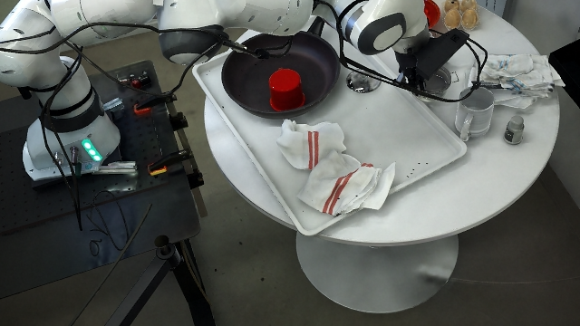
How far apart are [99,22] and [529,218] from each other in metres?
1.731

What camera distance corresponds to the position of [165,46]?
1139 mm

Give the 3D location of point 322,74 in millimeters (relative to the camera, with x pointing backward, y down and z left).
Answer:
(-1773, -237, -86)

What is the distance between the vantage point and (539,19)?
84.26 inches

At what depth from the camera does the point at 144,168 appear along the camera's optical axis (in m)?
1.511

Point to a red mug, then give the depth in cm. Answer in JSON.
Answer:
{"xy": [284, 97], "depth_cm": 165.6}

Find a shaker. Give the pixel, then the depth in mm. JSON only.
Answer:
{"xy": [514, 137], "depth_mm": 1557}

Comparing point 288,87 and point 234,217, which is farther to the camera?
point 234,217

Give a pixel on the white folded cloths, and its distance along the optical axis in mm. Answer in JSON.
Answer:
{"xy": [517, 65], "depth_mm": 1655}

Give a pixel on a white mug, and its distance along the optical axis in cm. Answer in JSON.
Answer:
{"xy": [480, 102], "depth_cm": 160.9}

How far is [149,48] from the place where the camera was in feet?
9.947

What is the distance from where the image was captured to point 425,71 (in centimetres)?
139.1

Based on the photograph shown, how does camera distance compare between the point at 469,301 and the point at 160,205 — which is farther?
the point at 469,301

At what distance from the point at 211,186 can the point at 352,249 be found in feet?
1.972

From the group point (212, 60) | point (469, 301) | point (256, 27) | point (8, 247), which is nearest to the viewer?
point (256, 27)

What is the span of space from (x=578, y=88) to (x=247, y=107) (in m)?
0.912

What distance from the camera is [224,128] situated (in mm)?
1700

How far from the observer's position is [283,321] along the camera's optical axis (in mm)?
2145

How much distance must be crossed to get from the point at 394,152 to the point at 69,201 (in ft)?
2.495

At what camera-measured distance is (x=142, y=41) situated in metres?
3.067

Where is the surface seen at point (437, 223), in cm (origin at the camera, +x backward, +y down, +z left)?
(-146.2, 13.3, -32.6)
